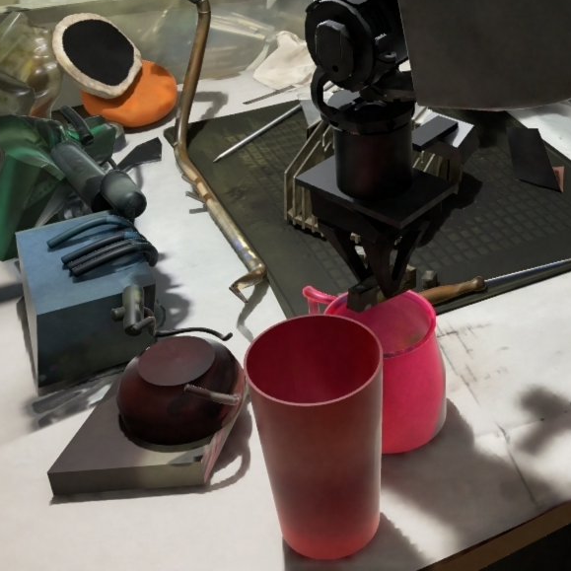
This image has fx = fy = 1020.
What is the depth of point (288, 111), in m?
1.373
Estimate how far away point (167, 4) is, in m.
1.402
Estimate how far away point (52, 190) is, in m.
1.079
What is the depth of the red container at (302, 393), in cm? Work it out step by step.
Actual size ≈ 17.8 cm
Opposite edges: (312, 314), (312, 558)
Apparent size = 558 − 314 = 244 px
Depth = focal length × actual size ÷ apparent size = 1020 × 17.8 ÷ 244 = 74.4 cm
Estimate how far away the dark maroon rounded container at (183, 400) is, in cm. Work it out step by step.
Actual size ≈ 14.4 cm
Opposite edges: (116, 491), (224, 345)
Apparent size = √((224 − 116)² + (491 − 345)²) = 182 px
Depth = focal length × actual size ÷ apparent size = 1020 × 14.4 ÷ 182 = 80.7 cm
